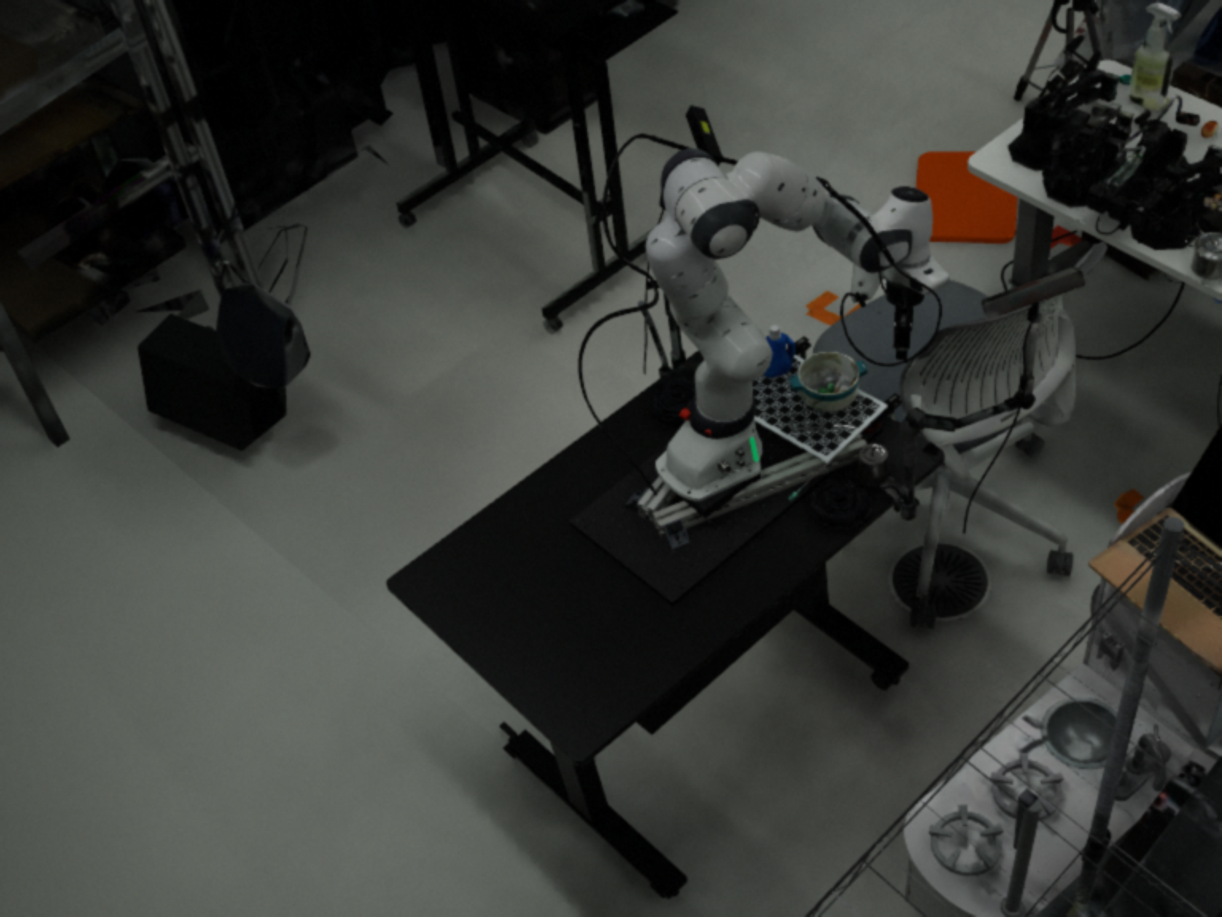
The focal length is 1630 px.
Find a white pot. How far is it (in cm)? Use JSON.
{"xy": [825, 363], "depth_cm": 342.3}
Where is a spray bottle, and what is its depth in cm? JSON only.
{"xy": [1148, 78], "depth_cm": 417.3}
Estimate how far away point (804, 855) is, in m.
3.618
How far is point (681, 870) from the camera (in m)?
3.624
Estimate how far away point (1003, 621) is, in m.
3.986
